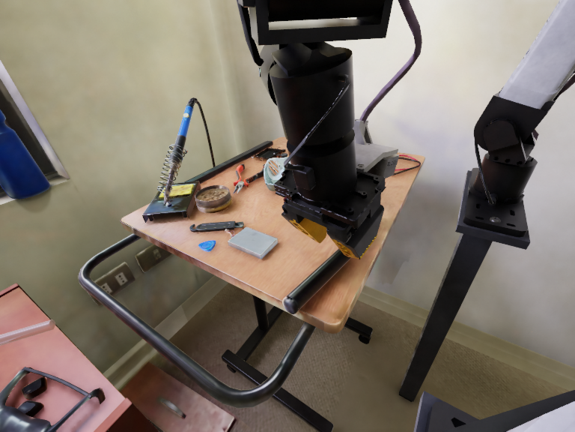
How far is the soldering iron stand @ (x=173, y=204) from where the picture was taken?

Judging by eye, the soldering iron stand @ (x=173, y=204) is 45cm from the camera.

the depth at the grey battery pack @ (x=239, y=241)?

The distance from the camera to the grey battery pack @ (x=239, y=241) comes out to 36cm.

does the small black cleaning brush @ (x=219, y=228) sit further than 80cm away from the lens
Reply YES or NO.

NO.

